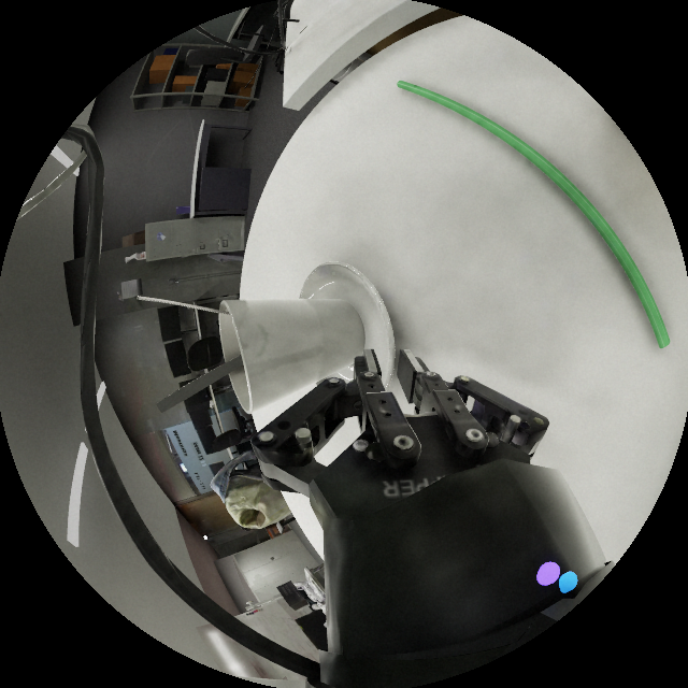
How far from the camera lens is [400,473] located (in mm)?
66

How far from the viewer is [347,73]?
0.146 metres

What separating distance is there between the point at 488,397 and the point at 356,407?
0.224 feet

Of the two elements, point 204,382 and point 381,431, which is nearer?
point 381,431

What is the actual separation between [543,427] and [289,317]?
0.162 meters

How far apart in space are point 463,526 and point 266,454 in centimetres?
6.5

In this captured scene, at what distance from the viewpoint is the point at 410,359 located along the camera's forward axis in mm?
148

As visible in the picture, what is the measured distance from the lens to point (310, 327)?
0.169 metres

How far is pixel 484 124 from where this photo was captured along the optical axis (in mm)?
83

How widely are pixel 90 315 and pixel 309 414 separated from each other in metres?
0.084

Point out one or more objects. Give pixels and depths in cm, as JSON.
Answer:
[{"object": "green straw", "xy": [478, 119], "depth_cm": 8.4}, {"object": "white mug", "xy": [329, 339], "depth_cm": 17.9}]

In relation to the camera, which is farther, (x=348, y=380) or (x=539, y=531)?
(x=348, y=380)

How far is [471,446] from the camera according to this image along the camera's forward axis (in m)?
0.065

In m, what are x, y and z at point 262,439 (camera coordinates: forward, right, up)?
(0.077, -0.028, -0.033)

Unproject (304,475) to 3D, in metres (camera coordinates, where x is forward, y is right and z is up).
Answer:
(0.073, -0.013, -0.045)

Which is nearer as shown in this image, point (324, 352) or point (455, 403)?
point (455, 403)

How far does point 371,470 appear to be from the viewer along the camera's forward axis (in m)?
0.068

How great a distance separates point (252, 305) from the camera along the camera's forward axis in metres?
0.155
